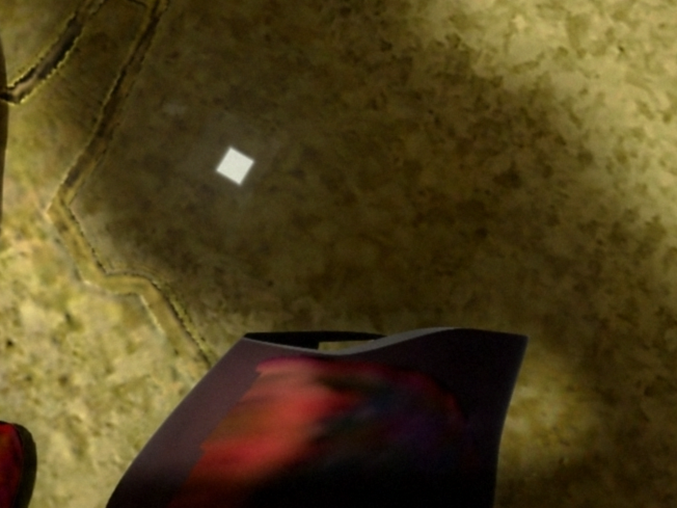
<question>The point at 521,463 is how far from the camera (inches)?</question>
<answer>Close to 6.3 in.</answer>
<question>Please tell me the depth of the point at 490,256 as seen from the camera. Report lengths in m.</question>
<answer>0.168 m or so.</answer>
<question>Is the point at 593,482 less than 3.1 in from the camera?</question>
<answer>no</answer>
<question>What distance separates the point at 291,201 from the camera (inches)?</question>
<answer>That's 6.5 in.</answer>
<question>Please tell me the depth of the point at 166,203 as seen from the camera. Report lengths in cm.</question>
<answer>About 16.1 cm.</answer>
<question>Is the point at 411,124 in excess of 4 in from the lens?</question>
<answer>yes</answer>
